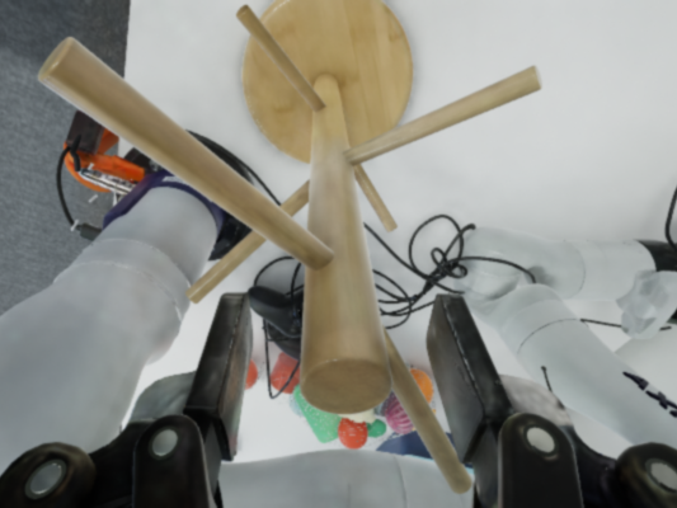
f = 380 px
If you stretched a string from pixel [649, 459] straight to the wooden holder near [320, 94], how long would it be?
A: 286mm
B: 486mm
A
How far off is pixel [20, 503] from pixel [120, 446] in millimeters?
16mm
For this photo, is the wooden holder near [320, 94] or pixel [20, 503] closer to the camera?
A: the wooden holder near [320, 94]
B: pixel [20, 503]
B
